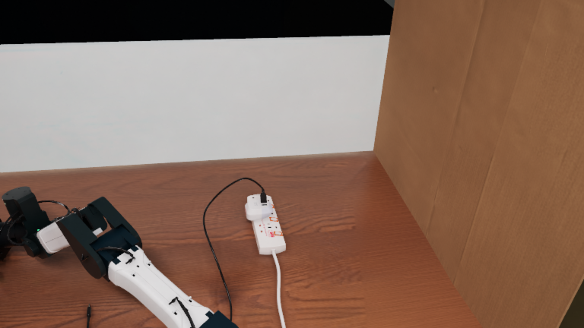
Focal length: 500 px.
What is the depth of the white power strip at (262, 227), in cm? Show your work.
Physical size ≈ 7.0 cm
Opposite edges: (253, 230), (279, 222)
Apparent size = sqrt((279 - 253)^2 + (230 - 222)^2) = 27 px
Distance from the camera = focal length * physical size / apparent size = 500 * 7.0 / 27 = 129.6 cm
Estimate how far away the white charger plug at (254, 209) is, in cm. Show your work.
Physical size ≈ 6.7 cm
Opposite edges: (245, 211), (272, 207)
Apparent size = sqrt((272 - 245)^2 + (211 - 207)^2) = 27 px
Distance from the camera = focal length * physical size / apparent size = 500 * 6.7 / 27 = 124.1 cm
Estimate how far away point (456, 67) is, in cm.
105.9
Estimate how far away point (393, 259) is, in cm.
120.7
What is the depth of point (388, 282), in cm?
114.4
